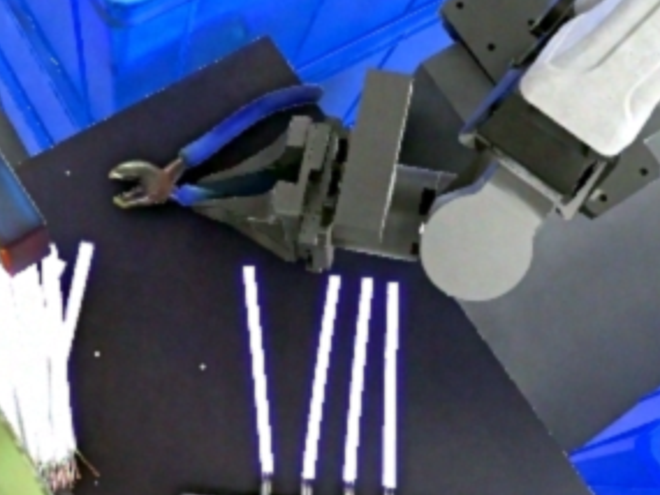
The point at (429, 93) is further than the point at (230, 491) by how much (cm)?
=> 13.4
What's the camera's distance to the blue handled cutting pliers @ (156, 188) (cm)?
=> 67.0
Is it more than 160 cm from the camera to the point at (204, 186)?
=> No
please estimate depth for the point at (422, 315)
Use cm.
=> 70.5
What's the depth to the point at (297, 299) (cm)?
=> 68.8
Distance from camera to the point at (165, 378): does it exceed 84 cm?
=> No
Estimate how far from the lens the point at (434, 392) is. Use cm.
=> 69.1
What's the spatial distance between the point at (165, 378) and the blue handled cutting pliers @ (156, 188) (cm)?
=> 13.1
